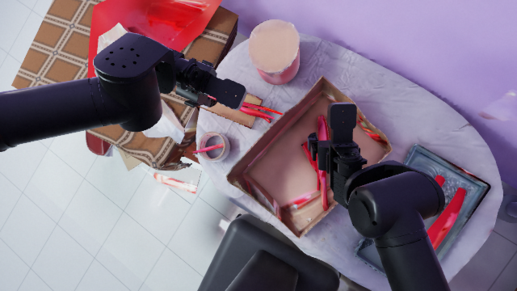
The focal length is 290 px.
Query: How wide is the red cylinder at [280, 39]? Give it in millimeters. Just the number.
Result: 131
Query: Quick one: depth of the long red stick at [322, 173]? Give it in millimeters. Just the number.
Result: 777
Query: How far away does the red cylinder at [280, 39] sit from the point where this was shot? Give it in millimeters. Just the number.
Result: 741
